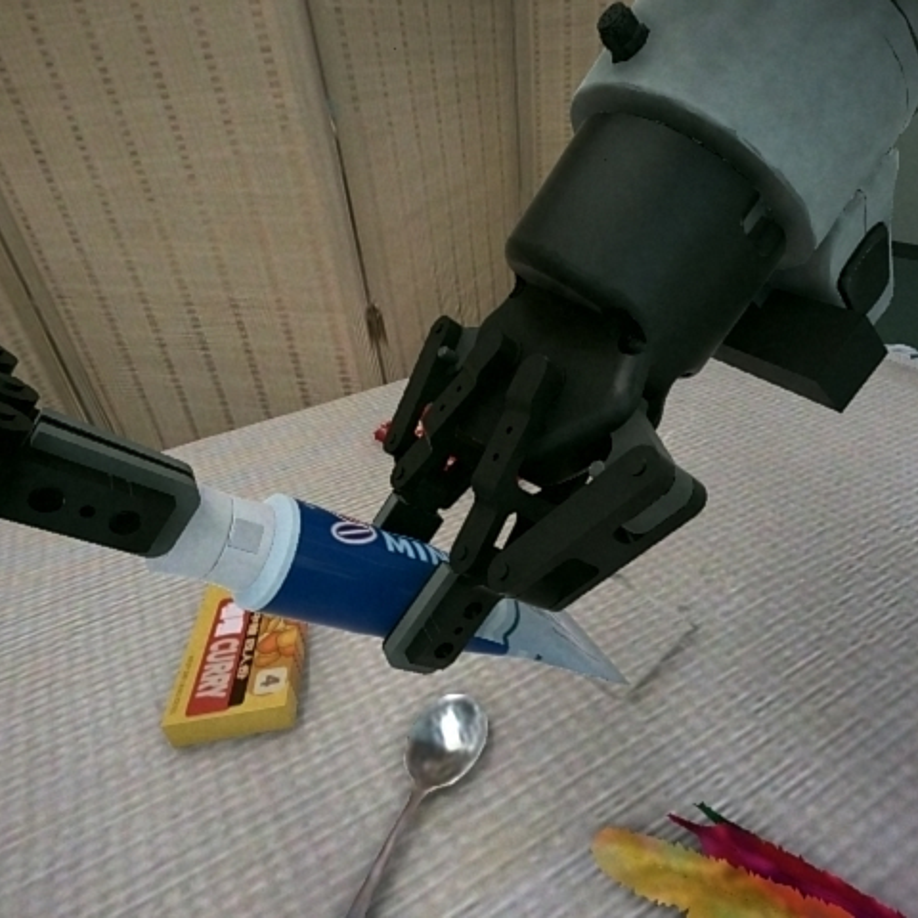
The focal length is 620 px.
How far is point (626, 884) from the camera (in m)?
0.275
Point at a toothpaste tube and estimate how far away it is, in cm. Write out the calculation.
Pixel: (360, 578)
Endpoints: (185, 526), (411, 601)
Span in pixels = √((411 − 185)² + (601 − 526)²) = 238 px
Physical span ≈ 7.1 cm
Depth = focal length × physical span ÷ span in pixels = 620 × 7.1 ÷ 238 = 18.5 cm
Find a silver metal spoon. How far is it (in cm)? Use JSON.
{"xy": [437, 737], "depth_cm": 34.3}
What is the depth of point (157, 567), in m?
0.160
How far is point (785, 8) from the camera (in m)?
0.149
